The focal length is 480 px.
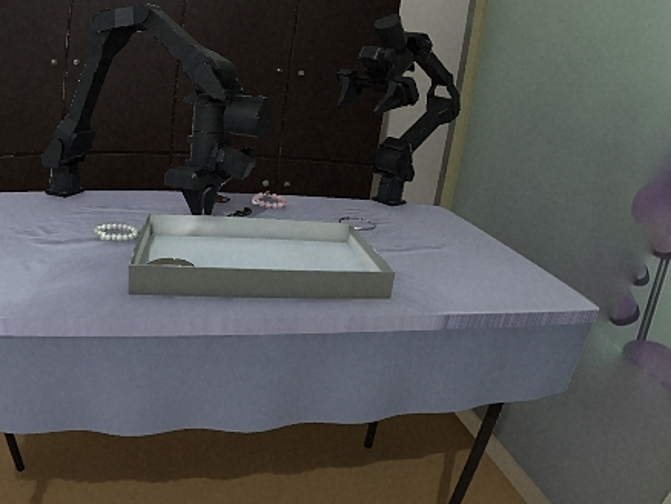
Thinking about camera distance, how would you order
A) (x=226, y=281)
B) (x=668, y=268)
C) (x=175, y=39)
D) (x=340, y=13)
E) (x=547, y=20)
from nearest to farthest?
(x=226, y=281) → (x=175, y=39) → (x=668, y=268) → (x=547, y=20) → (x=340, y=13)

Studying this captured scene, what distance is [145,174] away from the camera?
1.771 meters

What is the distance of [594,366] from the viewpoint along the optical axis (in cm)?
107.1

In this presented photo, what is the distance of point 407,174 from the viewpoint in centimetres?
111.4

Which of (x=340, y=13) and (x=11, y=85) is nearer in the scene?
(x=11, y=85)

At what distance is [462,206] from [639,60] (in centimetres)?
83.4

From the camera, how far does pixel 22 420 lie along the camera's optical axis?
48.6 cm

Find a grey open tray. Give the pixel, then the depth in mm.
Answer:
(315, 260), 722 mm

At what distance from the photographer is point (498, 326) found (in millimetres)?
648

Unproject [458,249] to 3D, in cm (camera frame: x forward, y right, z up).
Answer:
(89.5, 23.4, 0.6)

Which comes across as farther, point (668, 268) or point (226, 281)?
point (668, 268)

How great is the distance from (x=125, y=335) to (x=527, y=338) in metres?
0.563

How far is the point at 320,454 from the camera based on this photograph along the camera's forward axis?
1.351 meters

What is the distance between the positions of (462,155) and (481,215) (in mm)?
246

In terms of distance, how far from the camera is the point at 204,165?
0.777 meters

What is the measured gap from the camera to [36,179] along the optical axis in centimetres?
161.8

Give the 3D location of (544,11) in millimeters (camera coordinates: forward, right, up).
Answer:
(1227, 620, 731)

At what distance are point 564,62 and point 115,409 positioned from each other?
4.378ft
